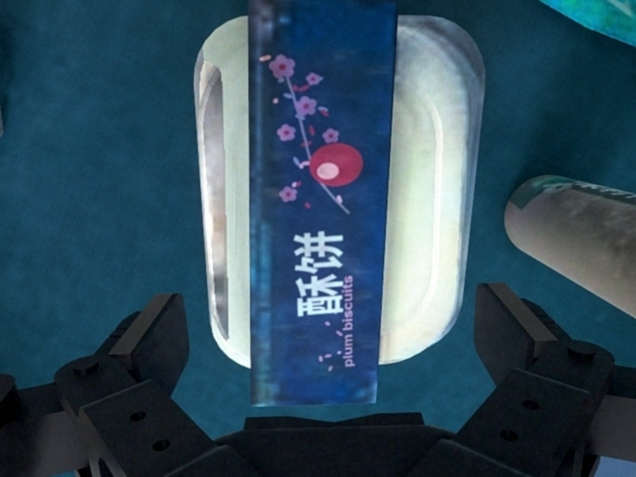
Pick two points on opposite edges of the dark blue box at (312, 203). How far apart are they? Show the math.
Physical span ≈ 5.8 cm
Edge pixels: (249, 203), (387, 203)
Apparent span = 387 − 249 = 138 px
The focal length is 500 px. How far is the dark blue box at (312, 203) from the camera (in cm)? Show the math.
Distance = focal length × physical span / apparent span = 500 × 5.8 / 138 = 21.0 cm
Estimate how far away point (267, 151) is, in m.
0.20
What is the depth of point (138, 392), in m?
0.09
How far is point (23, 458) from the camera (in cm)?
9.8
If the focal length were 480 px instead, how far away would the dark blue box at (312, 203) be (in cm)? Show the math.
Distance = focal length × physical span / apparent span = 480 × 5.8 / 138 = 20.2 cm
